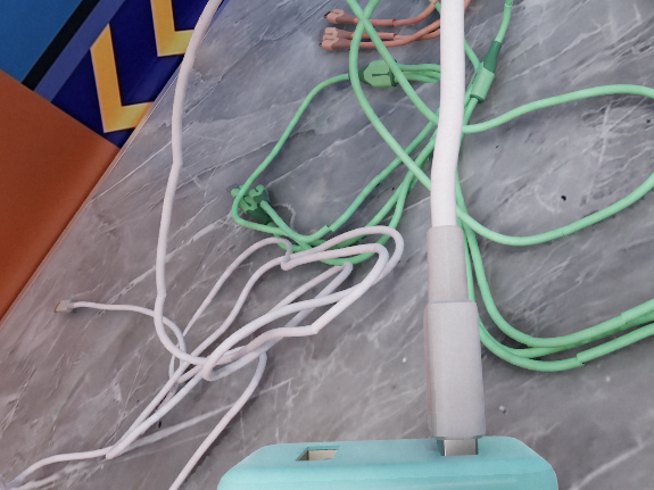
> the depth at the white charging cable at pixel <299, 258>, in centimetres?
31.4 centimetres.
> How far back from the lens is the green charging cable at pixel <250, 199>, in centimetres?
40.7 centimetres.
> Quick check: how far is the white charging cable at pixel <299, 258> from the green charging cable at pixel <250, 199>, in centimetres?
10.3 centimetres.
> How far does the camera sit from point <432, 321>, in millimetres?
85 millimetres.
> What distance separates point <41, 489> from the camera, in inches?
16.3 inches.
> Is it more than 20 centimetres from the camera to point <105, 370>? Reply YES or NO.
YES.
